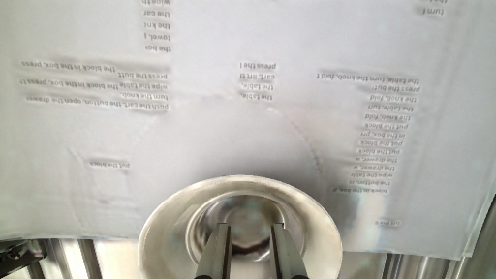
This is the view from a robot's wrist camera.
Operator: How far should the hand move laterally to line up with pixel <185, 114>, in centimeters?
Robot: 3 cm left.
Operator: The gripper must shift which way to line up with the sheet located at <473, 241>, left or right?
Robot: Right.
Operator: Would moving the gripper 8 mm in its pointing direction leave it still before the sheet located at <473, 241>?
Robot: Yes.
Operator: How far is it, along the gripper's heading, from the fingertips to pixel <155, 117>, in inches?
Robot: Around 1 in.
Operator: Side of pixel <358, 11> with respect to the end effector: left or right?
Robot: Right.
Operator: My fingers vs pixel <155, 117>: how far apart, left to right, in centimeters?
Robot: 5 cm left.
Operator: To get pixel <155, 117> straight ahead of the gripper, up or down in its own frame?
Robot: Up.
